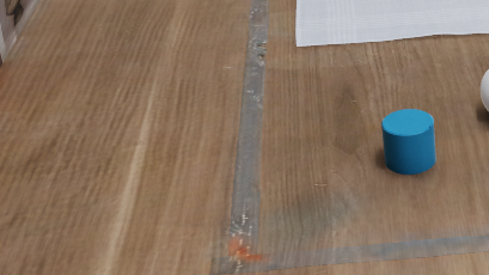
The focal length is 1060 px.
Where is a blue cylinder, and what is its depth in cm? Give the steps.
Pixel: (401, 126)
Edge pixels: (406, 108), (411, 174)
Size in the image = √((411 - 406)² + (174 - 108)²) = 66 px
Real size ≈ 5.6 cm
Depth = focal length · real size / size in the image = 1060 · 5.6 / 66 = 89.9 cm
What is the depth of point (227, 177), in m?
0.886
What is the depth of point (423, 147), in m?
0.860
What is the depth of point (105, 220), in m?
0.842
